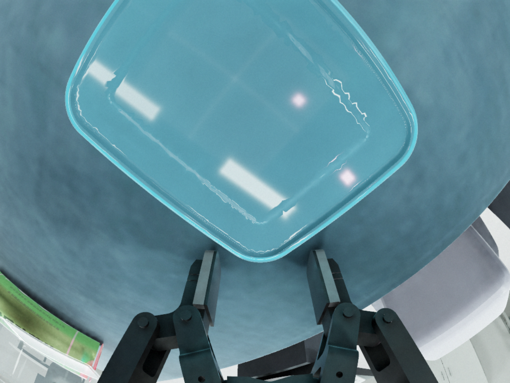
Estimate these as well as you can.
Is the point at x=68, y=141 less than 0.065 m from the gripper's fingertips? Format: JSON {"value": false}
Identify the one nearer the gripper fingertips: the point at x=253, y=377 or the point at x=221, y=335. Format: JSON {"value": "point at x=221, y=335"}
